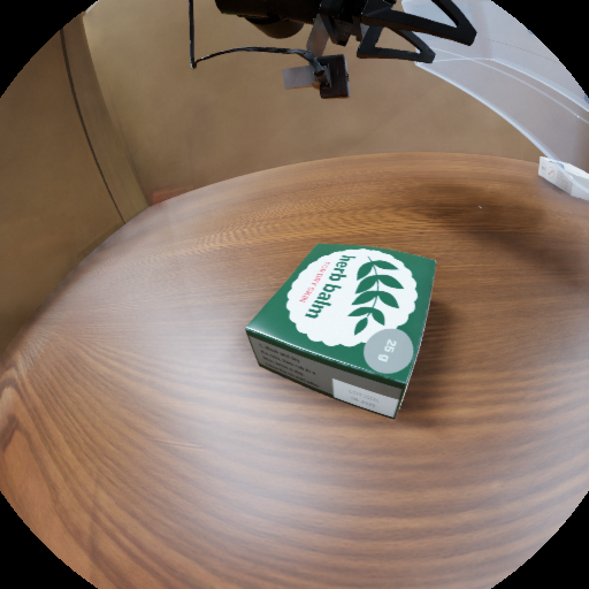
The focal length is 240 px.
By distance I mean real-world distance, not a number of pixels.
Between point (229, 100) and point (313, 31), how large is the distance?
0.40 m

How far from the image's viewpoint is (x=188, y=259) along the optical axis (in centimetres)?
21.9

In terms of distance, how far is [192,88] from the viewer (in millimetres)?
380

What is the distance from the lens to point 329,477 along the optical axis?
64 millimetres

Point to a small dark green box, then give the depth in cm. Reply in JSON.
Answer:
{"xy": [329, 308], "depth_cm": 8.8}

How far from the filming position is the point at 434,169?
292mm

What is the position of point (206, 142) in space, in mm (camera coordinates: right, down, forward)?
(-210, -364, 478)

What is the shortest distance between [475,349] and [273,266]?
13.5 cm

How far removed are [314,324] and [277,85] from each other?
0.53 metres

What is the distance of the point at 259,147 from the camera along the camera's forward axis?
47.8 centimetres

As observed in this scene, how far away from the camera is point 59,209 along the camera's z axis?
13.31 inches

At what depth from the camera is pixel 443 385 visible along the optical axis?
7.8cm

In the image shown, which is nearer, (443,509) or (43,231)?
(443,509)

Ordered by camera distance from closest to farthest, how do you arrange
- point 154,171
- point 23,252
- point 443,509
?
point 443,509, point 23,252, point 154,171

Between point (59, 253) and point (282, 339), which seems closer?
point (282, 339)

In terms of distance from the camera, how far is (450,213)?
178mm

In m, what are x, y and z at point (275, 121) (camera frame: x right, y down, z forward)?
(-0.041, -0.370, 0.430)

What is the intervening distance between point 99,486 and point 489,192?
408mm
